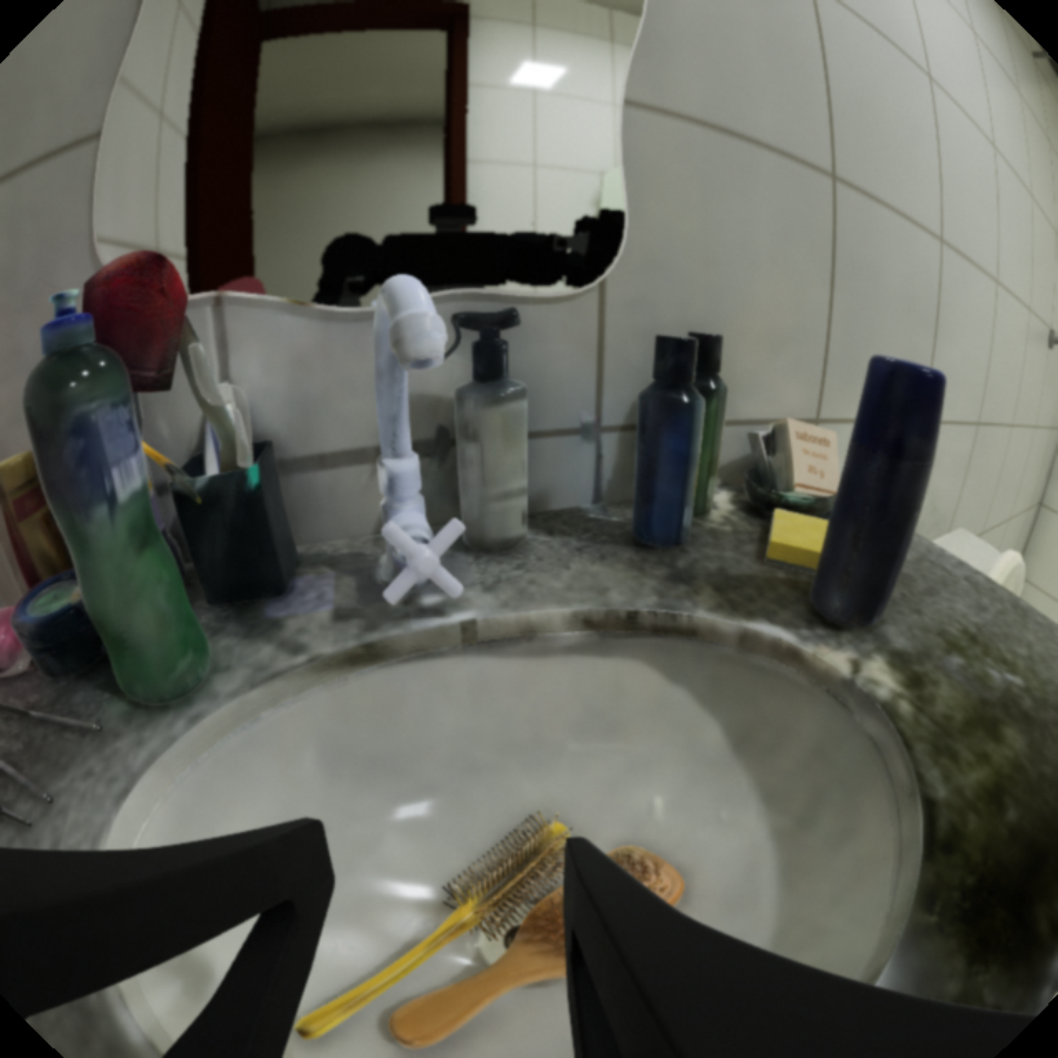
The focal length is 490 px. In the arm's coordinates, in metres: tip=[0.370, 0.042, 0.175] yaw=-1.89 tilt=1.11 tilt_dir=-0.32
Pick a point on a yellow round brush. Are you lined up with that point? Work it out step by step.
Yellow round brush: pixel (323, 1018)
Where the gripper would land if lowered vertically: (504, 1015)
Offset right in the picture ~ -0.078 m
Offset up in the picture ~ -0.019 m
Picture right, in the arm's axes = (cos(yaw), sin(yaw)) = (cos(-1.89), sin(-1.89)) = (-0.314, -0.949)
Picture up, in the arm's axes = (-sin(yaw), cos(yaw)) = (0.949, -0.314)
Move = offset right * picture right + offset up * picture up = -0.078 * (-0.314, -0.949) + (-0.019) * (0.949, -0.314) = (0.006, 0.080) m
New position = tip + move = (0.370, 0.042) + (0.006, 0.080) = (0.376, 0.122) m
Length of the move = sqrt(0.006**2 + 0.080**2) = 0.080 m
Lined up (within 0.02 m)? 0.080 >= 0.02, so no
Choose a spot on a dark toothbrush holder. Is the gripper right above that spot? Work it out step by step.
Dark toothbrush holder: pixel (244, 529)
Where the gripper would land if lowered vertically: (504, 1015)
Offset right in the picture ~ -0.164 m
Offset up in the picture ~ 0.208 m
Picture right, in the arm's axes = (cos(yaw), sin(yaw)) = (cos(-1.89), sin(-1.89)) = (-0.314, -0.949)
Picture up, in the arm's axes = (-sin(yaw), cos(yaw)) = (0.949, -0.314)
Move = offset right * picture right + offset up * picture up = -0.164 * (-0.314, -0.949) + 0.208 * (0.949, -0.314) = (0.249, 0.090) m
New position = tip + move = (0.370, 0.042) + (0.249, 0.090) = (0.619, 0.132) m
Length of the move = sqrt(0.249**2 + 0.090**2) = 0.265 m
Lined up (within 0.02 m)? 0.265 >= 0.02, so no
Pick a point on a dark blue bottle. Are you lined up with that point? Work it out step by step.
Dark blue bottle: pixel (847, 551)
Where the gripper would land if lowered vertically: (504, 1015)
Offset right in the picture ~ 0.204 m
Offset up in the picture ~ 0.181 m
Picture right, in the arm's axes = (cos(yaw), sin(yaw)) = (cos(-1.89), sin(-1.89)) = (-0.314, -0.949)
Picture up, in the arm's axes = (-sin(yaw), cos(yaw)) = (0.949, -0.314)
Move = offset right * picture right + offset up * picture up = 0.204 * (-0.314, -0.949) + 0.181 * (0.949, -0.314) = (0.108, -0.250) m
New position = tip + move = (0.370, 0.042) + (0.108, -0.250) = (0.478, -0.208) m
Length of the move = sqrt(0.108**2 + (-0.250)**2) = 0.272 m
Lined up (within 0.02 m)? 0.272 >= 0.02, so no
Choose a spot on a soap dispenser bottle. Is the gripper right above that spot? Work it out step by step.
Soap dispenser bottle: pixel (500, 484)
Where the gripper would land if lowered vertically: (504, 1015)
Offset right in the picture ~ -0.004 m
Offset up in the picture ~ 0.274 m
Picture right, in the arm's axes = (cos(yaw), sin(yaw)) = (cos(-1.89), sin(-1.89)) = (-0.314, -0.949)
Picture up, in the arm's axes = (-sin(yaw), cos(yaw)) = (0.949, -0.314)
Move = offset right * picture right + offset up * picture up = -0.004 * (-0.314, -0.949) + 0.274 * (0.949, -0.314) = (0.261, -0.082) m
New position = tip + move = (0.370, 0.042) + (0.261, -0.082) = (0.631, -0.040) m
Length of the move = sqrt(0.261**2 + (-0.082)**2) = 0.274 m
Lined up (within 0.02 m)? 0.274 >= 0.02, so no
